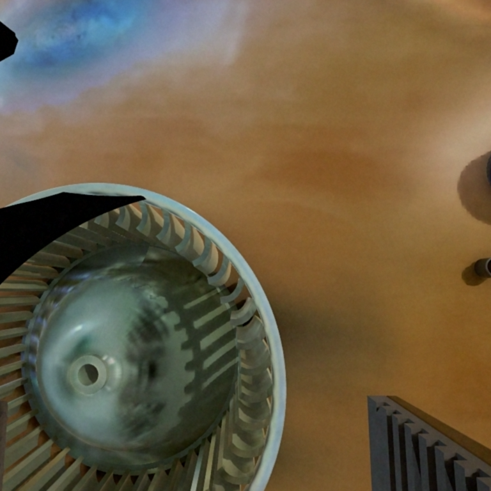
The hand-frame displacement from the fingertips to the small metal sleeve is 14.6cm right, 4.3cm up and 9.4cm forward.
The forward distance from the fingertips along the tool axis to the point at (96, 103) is 12.0cm.
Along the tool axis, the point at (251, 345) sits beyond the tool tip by 4.8cm.
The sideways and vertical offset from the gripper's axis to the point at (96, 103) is 7.0cm left and 15.0cm up.
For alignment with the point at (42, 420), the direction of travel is left.
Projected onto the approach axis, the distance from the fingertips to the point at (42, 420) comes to 11.1cm.
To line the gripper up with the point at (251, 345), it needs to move 1.9cm right.
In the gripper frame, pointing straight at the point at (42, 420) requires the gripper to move down.
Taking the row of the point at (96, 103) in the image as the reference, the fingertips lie below it.
